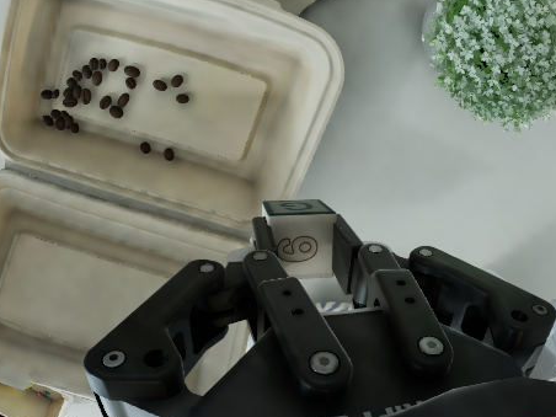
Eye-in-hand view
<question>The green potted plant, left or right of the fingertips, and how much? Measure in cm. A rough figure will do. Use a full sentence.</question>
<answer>The left/right gap between the gripper fingers and the green potted plant measures 13 centimetres to the right.</answer>
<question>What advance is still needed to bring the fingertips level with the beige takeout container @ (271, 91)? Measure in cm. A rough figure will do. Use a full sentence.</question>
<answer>The forward distance from the fingertips along the gripper's axis to the beige takeout container @ (271, 91) is 13 centimetres.</answer>
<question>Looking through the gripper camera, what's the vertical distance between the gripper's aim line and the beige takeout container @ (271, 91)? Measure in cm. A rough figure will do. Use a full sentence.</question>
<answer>According to the wrist camera, the beige takeout container @ (271, 91) sits relative to the claw's center line at 6 centimetres up.</answer>
